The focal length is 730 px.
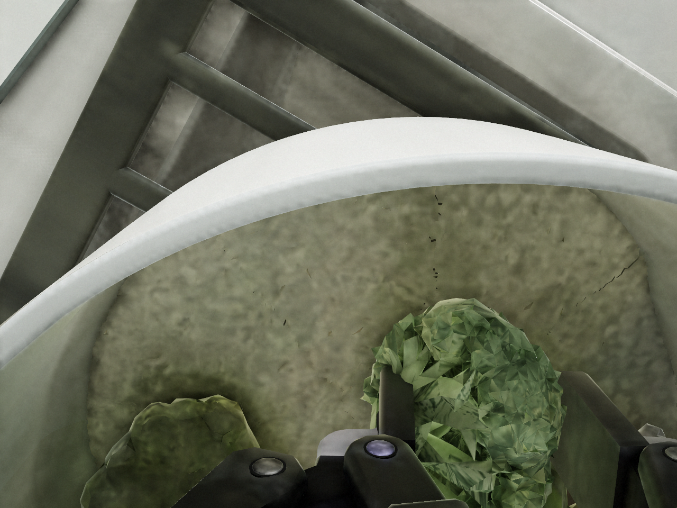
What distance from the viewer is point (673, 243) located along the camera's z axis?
0.181 meters

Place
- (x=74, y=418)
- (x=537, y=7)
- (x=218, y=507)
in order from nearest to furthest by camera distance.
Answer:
(x=218, y=507), (x=74, y=418), (x=537, y=7)

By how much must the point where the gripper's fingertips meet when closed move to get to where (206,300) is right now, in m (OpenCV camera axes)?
(-0.066, -0.023, 0.020)

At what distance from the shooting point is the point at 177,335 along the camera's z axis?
19.2 centimetres

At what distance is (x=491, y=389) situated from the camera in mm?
138

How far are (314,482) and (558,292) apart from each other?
0.097 metres

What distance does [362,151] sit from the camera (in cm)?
10.2

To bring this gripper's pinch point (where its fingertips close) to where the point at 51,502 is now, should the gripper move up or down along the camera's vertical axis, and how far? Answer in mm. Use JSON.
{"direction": "down", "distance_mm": 31}

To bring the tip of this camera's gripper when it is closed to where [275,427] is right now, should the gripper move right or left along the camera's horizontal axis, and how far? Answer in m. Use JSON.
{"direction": "left", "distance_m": 0.049}

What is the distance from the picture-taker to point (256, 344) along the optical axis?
19.4 cm

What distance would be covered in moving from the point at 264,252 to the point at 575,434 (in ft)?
0.273

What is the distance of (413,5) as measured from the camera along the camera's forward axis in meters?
0.229

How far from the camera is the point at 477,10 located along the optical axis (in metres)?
0.230

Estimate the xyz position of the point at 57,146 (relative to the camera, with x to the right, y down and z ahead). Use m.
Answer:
(-0.093, -0.036, 0.244)

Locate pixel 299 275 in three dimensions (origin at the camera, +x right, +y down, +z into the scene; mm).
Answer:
(-10, 6, 185)

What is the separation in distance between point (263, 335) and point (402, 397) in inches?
2.23

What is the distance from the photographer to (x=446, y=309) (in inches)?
5.80

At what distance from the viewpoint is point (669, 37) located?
0.789ft

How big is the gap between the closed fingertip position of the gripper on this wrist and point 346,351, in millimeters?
39

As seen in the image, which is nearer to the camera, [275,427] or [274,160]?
[274,160]

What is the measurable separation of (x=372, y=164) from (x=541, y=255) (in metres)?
0.107

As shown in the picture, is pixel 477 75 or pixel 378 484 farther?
pixel 477 75

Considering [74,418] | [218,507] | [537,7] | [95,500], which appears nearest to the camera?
[218,507]

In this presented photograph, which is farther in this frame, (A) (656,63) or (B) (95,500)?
(A) (656,63)

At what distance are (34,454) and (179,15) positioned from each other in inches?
4.61

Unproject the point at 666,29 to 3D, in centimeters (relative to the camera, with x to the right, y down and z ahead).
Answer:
(10.7, -7.3, 24.0)

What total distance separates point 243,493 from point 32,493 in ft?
0.338
